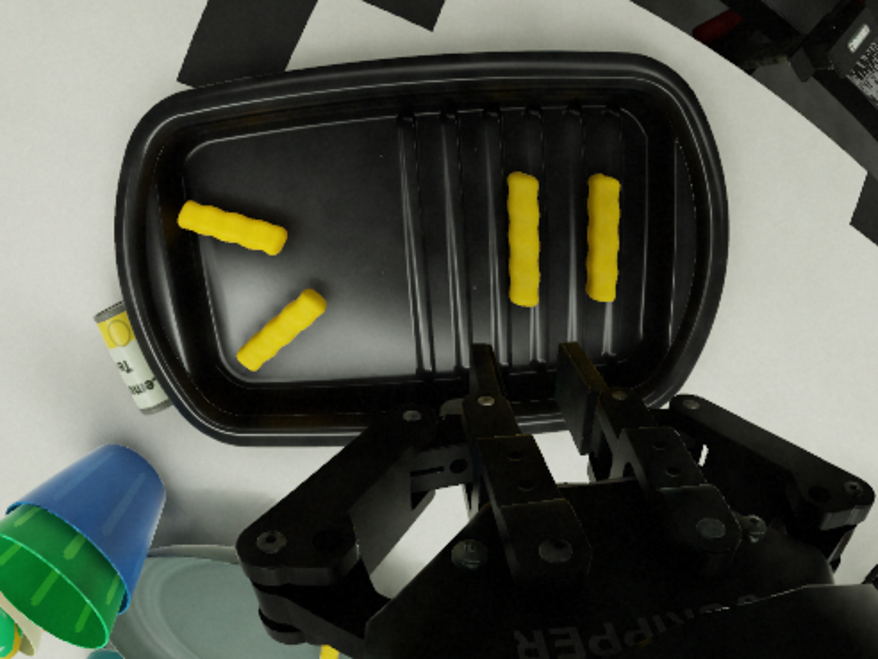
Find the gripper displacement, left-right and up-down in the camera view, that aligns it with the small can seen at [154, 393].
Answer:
Left: 15.8 cm; down: 3.0 cm
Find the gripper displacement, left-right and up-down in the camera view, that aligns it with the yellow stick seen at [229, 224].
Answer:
Left: 11.4 cm; up: 4.5 cm
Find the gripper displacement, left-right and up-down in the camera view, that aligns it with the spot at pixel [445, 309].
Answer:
Left: 2.6 cm; up: 0.4 cm
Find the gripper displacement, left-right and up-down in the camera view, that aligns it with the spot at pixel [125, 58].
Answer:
Left: 17.3 cm; up: 12.3 cm
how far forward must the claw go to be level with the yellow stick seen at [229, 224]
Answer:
4.0 cm
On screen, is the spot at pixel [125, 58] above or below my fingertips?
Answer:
Above
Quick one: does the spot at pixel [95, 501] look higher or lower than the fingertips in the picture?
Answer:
Lower
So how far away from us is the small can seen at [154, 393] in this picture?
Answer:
20.4 cm
